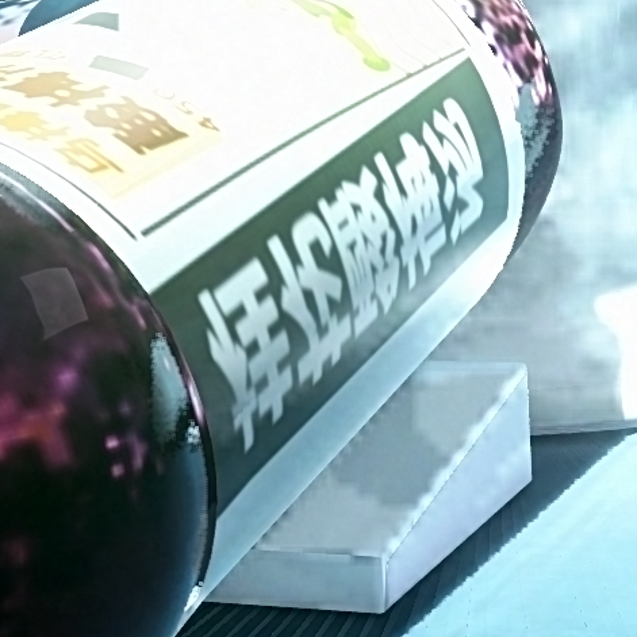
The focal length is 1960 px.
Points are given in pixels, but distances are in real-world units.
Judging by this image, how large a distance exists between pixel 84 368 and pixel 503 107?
0.370 ft

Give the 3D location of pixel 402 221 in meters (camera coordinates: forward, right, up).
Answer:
(0.237, 0.010, 0.012)

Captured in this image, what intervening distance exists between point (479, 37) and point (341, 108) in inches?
1.82

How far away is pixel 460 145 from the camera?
0.843 ft

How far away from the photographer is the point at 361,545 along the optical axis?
0.239 m

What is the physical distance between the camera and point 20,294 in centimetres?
17.5

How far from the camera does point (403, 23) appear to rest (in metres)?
0.260

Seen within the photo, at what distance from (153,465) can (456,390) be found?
0.106 metres

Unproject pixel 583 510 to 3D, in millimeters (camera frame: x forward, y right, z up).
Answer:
(275, 37, -27)

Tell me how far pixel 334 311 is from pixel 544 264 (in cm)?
12.7

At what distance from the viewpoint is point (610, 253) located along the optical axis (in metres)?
0.341

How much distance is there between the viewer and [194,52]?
226 millimetres

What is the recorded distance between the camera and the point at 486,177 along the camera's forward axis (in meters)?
0.264

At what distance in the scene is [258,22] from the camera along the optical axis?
9.43 inches
